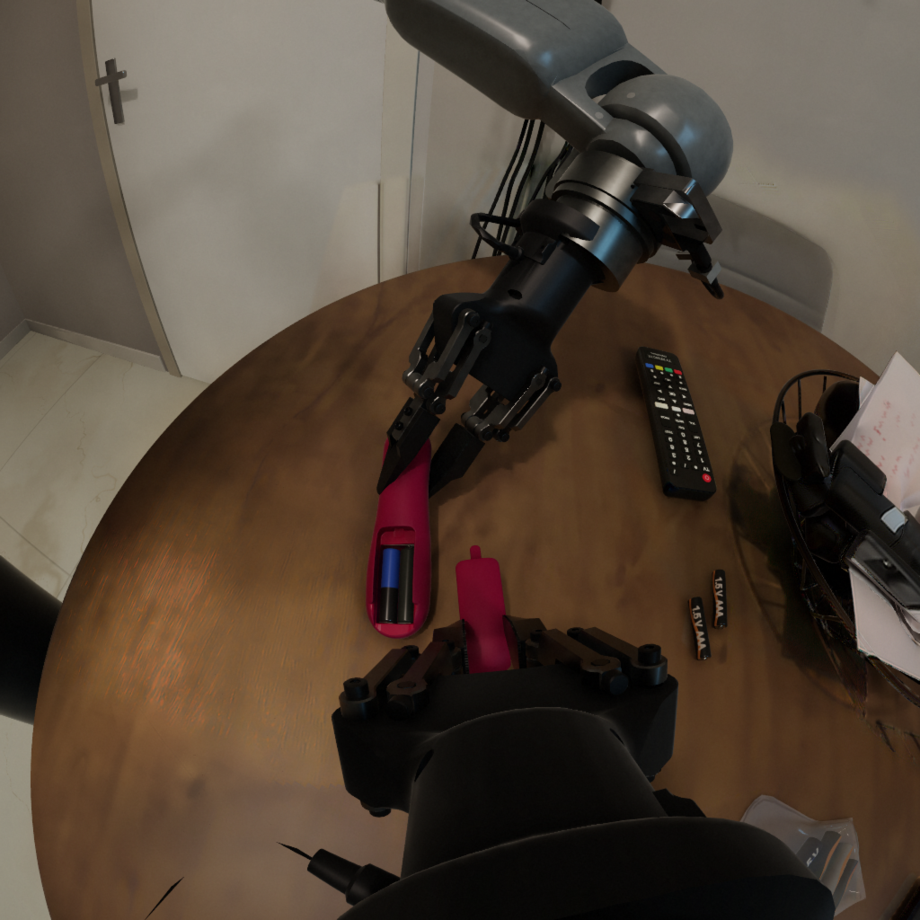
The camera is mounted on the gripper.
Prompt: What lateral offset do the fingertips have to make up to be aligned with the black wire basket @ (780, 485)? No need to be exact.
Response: 0.18 metres right

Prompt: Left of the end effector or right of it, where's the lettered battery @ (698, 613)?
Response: right

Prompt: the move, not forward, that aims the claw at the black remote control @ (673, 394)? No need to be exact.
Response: 0.18 metres right, then 0.15 metres up

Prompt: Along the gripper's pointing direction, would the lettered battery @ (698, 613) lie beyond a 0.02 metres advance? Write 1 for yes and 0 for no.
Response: 1

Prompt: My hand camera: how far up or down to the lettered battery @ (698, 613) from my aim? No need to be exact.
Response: 0.02 metres down

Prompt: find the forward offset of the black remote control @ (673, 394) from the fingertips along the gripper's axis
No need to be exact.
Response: 0.16 metres

